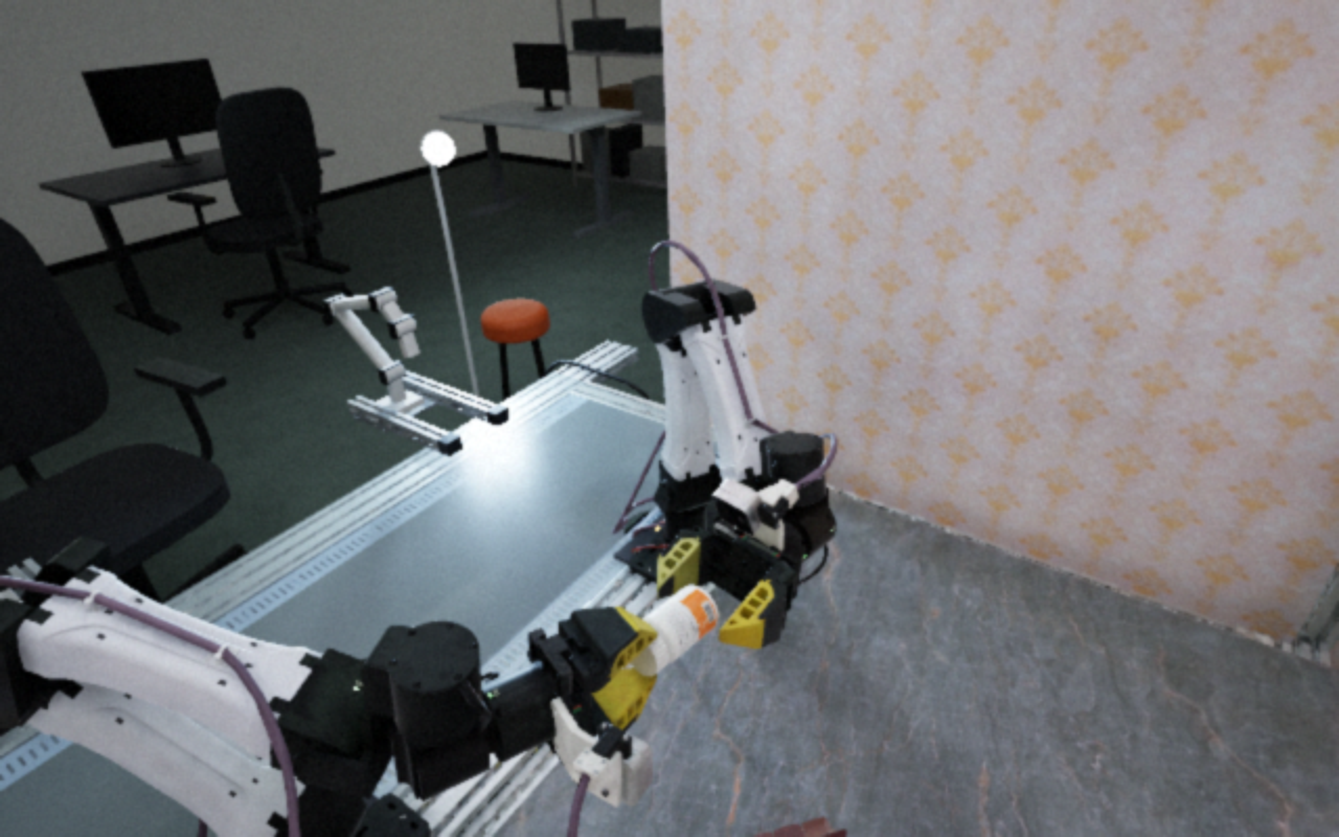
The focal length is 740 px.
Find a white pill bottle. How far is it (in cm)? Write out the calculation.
Location: (701, 614)
Endpoints: (667, 598), (698, 639)
Apparent span = sqrt((698 - 667)^2 + (639 - 598)^2) = 51 px
Actual span ≈ 4.3 cm
Distance = focal length * actual span / apparent span = 740 * 4.3 / 51 = 62.4 cm
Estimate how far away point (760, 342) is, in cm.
127.2
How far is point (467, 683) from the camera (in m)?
0.469
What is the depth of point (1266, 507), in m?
0.936
